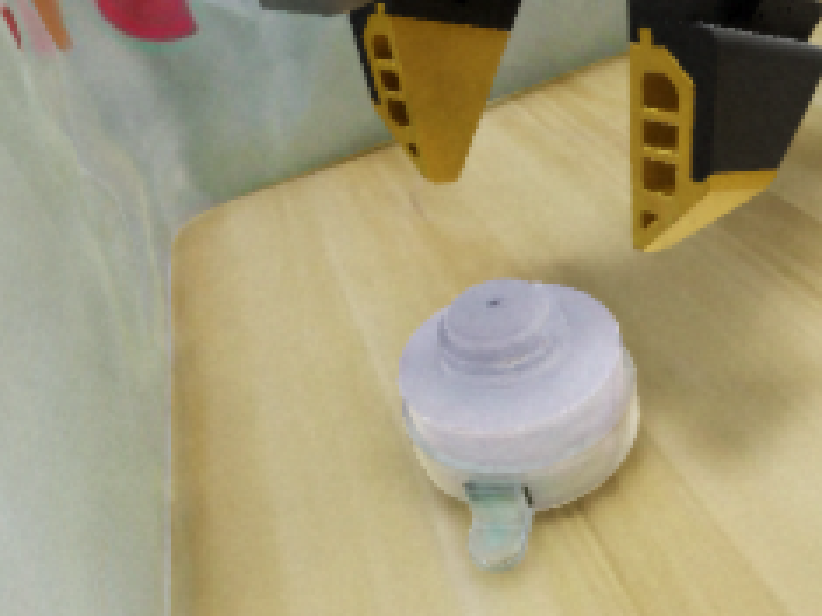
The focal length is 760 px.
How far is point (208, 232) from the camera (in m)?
0.51
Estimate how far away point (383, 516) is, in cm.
28.6
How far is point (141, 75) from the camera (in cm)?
46.6
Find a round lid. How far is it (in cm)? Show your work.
Pixel: (519, 404)
Edges: (466, 290), (574, 499)
Size in pixels = √((574 − 466)² + (499 − 290)²) = 235 px
Actual size ≈ 8.2 cm
Distance = focal length × actual size ÷ size in pixels = 760 × 8.2 ÷ 235 = 26.5 cm
